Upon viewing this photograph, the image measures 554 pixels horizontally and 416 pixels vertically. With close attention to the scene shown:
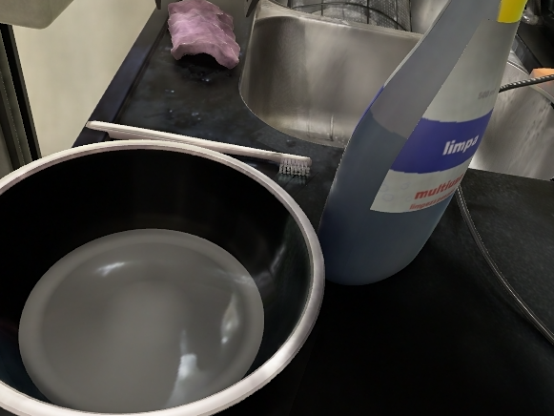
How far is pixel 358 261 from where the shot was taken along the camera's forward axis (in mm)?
303

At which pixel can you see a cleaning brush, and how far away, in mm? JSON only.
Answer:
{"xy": [294, 160], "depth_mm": 404}

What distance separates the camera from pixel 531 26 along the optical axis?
785 mm

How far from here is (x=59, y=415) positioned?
0.567ft

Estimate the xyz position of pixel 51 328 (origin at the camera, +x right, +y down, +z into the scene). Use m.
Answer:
(-0.120, 0.064, 0.258)

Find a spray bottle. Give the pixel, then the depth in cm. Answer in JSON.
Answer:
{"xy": [383, 209], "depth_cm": 27.3}

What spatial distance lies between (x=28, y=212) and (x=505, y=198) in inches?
14.66

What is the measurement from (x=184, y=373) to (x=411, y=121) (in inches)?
6.83

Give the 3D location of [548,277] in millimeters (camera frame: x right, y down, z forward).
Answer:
(204, 52, 361)

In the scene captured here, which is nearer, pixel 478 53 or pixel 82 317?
pixel 478 53

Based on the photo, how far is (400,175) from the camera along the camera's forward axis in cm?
25.9

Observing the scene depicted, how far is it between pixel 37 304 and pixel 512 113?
684 millimetres

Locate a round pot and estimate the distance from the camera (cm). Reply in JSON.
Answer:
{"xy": [117, 233], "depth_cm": 31.3}

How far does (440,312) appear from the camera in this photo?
32.0cm

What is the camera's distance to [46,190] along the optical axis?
0.277 metres

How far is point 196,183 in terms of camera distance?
311 mm

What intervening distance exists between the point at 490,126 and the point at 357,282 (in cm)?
54.9

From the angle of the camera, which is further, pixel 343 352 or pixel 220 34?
pixel 220 34

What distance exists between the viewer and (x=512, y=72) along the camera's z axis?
0.714 metres

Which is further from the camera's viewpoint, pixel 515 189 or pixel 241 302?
pixel 515 189

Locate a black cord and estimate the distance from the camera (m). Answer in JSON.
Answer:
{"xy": [544, 332], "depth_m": 0.314}
